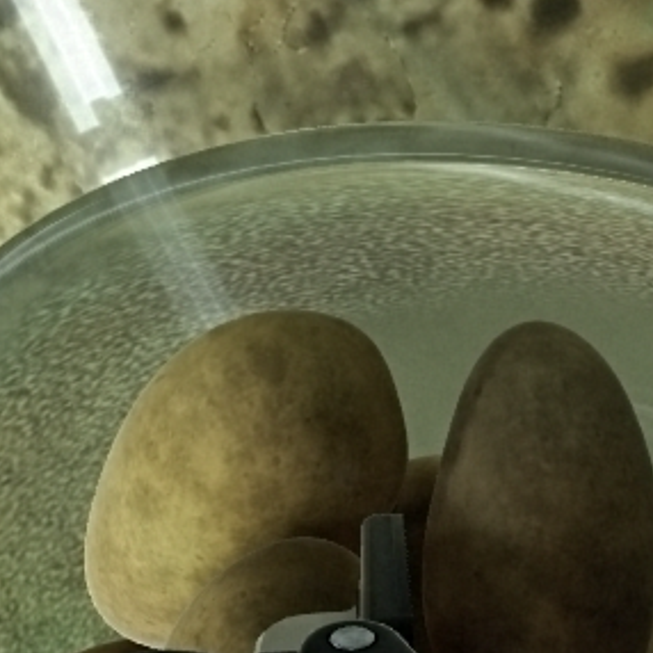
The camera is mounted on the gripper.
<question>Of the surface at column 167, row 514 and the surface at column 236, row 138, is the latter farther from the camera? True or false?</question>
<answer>True</answer>
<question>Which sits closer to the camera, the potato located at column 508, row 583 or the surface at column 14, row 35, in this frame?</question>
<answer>The potato located at column 508, row 583</answer>
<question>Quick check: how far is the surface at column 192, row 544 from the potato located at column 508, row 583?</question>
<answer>6.0 cm</answer>
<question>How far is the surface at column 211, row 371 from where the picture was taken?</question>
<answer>19.9 cm</answer>
